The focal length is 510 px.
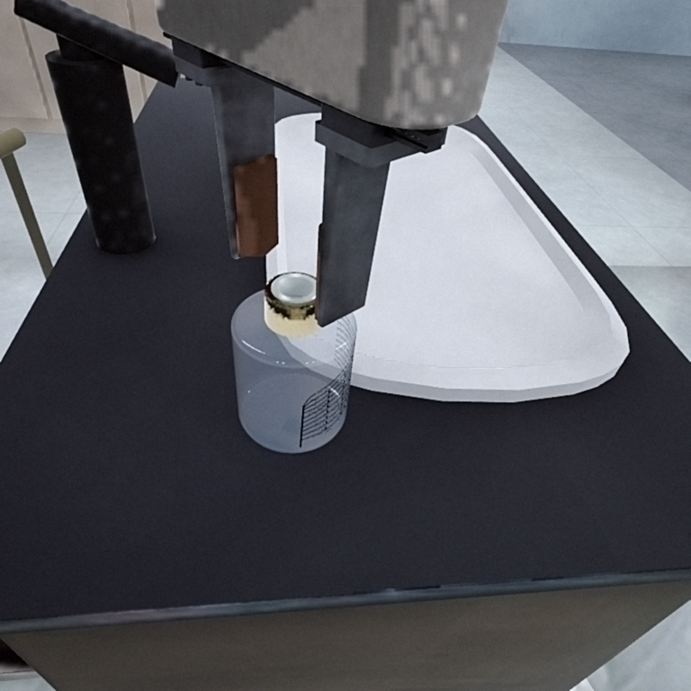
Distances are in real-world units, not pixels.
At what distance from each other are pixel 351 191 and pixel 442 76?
0.190 feet

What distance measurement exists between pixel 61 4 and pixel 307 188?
0.866 ft

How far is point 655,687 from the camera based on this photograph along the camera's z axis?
92.8 cm

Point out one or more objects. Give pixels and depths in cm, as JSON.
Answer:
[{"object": "translucent blue-grey bottle", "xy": [272, 382], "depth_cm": 25.5}]

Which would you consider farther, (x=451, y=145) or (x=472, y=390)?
(x=451, y=145)

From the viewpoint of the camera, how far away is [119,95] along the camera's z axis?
35.9 centimetres

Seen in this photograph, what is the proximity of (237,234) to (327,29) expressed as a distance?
0.125m

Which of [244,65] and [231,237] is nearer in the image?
[244,65]

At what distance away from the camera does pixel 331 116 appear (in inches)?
6.17

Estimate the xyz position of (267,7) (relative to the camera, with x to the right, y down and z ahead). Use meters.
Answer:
(-0.023, -0.101, 0.152)

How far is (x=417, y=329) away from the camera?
385 mm

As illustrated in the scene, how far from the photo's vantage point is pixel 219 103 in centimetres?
21.0

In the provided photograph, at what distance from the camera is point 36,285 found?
163.7 cm

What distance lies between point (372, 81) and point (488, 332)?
0.923ft

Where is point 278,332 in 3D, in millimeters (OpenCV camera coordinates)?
(-34, -7, 256)

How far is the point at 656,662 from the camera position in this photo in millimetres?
960

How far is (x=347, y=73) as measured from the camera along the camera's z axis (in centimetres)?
13.9
